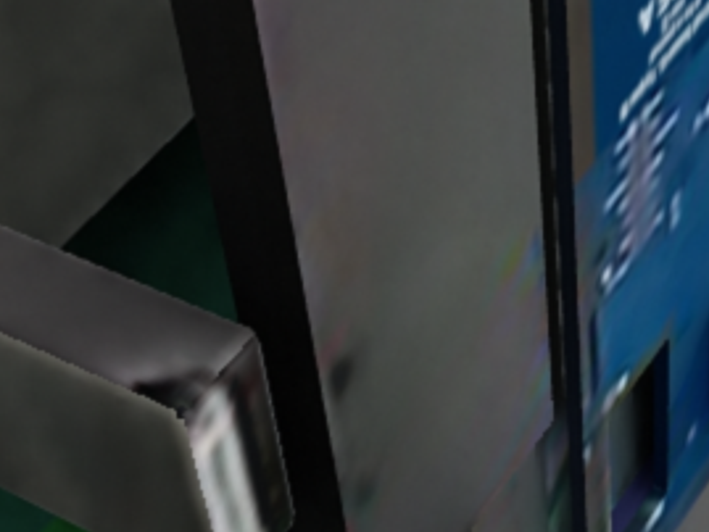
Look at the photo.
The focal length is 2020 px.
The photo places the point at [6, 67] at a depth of 26.7 centimetres.
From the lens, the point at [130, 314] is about 15.0 centimetres away.
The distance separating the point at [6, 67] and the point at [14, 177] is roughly 1.7 centimetres.
